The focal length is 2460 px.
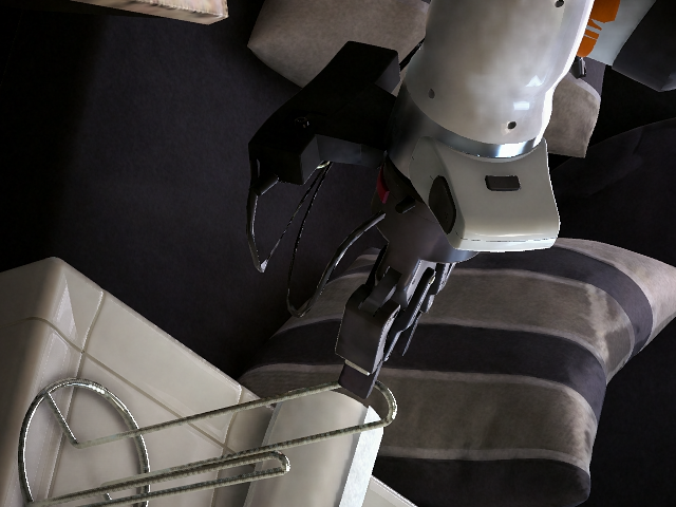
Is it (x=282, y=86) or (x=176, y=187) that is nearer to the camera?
(x=176, y=187)

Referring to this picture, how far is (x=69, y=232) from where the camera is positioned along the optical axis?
2.504 meters

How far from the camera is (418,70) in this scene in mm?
1396

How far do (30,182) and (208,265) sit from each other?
9.26 inches

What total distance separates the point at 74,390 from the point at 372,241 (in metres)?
1.177

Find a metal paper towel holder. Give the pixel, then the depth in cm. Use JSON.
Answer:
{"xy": [200, 469], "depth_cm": 157.8}

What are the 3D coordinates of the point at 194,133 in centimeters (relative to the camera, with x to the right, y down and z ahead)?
(-15.6, -13.1, 268.7)

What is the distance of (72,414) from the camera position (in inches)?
68.59

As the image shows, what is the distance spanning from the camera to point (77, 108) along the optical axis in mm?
2557

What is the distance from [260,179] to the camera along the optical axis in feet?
4.612

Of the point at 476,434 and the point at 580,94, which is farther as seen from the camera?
the point at 580,94

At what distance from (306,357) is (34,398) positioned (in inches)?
34.71

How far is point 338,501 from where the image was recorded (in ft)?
5.969

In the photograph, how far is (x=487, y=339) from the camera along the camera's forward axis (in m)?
2.525

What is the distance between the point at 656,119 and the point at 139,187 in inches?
29.22

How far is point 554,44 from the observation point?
4.422ft

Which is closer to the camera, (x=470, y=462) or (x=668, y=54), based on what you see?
(x=668, y=54)

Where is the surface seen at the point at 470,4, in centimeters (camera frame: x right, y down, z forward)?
(7.2, -13.6, 134.1)
